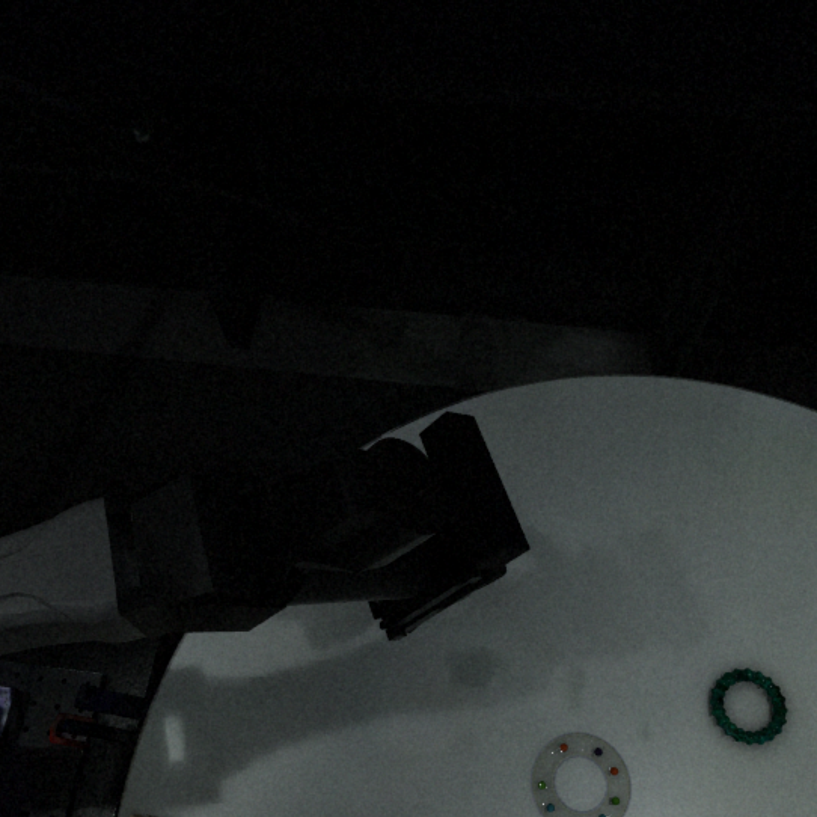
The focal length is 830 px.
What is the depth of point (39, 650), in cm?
87.2
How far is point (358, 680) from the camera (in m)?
0.741
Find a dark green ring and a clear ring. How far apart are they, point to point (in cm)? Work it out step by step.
Dark green ring: at (715, 703), depth ≈ 71.1 cm
Clear ring: at (594, 748), depth ≈ 68.9 cm
Difference in the image plane ≈ 11.3 cm
Depth difference = 71.1 − 68.9 = 2.2 cm
Total distance = √(difference in the image plane² + depth difference²) = √(11.3² + 2.2²) = 11.5 cm
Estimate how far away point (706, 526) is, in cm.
78.5
